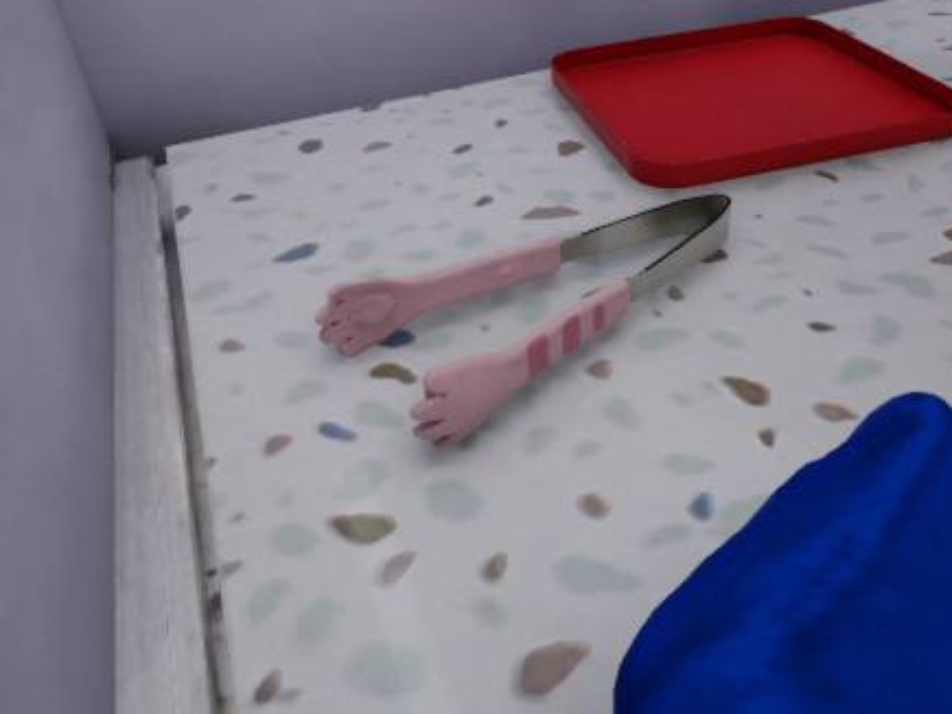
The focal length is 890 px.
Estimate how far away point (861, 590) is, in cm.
11.5
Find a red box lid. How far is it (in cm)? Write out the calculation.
Location: (670, 132)
Opposite edges: (586, 125), (923, 73)
Size in pixels = √((923 - 586)² + (125 - 73)²) = 341 px
Real size ≈ 19.7 cm
Distance = focal length · real size / size in pixels = 890 · 19.7 / 341 = 51.4 cm
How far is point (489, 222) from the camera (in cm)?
41.5
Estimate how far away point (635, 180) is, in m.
0.438
